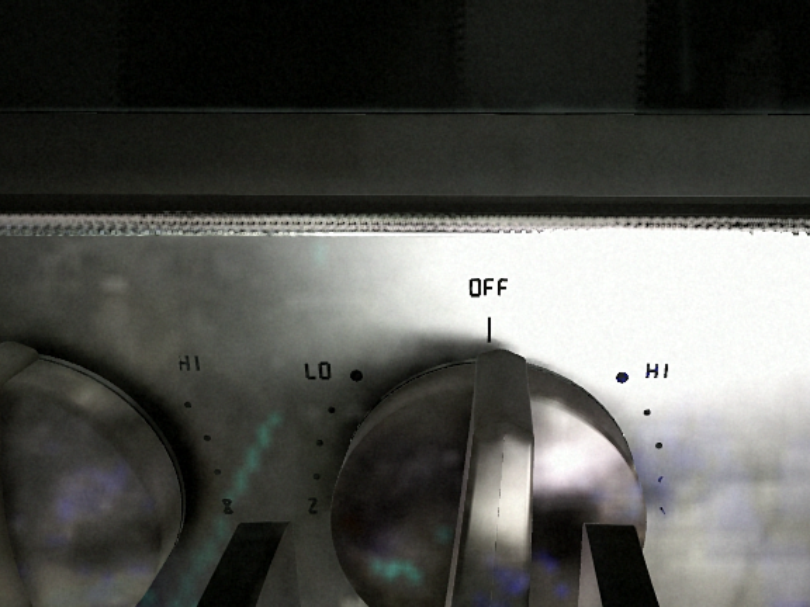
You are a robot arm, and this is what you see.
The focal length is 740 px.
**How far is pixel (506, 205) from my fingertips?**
Around 6.0cm to pixel (506, 205).

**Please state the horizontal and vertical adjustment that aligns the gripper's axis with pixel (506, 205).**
The gripper should go 1.1cm right and 4.9cm up.

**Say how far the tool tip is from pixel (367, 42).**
I'd put it at 8.6cm.

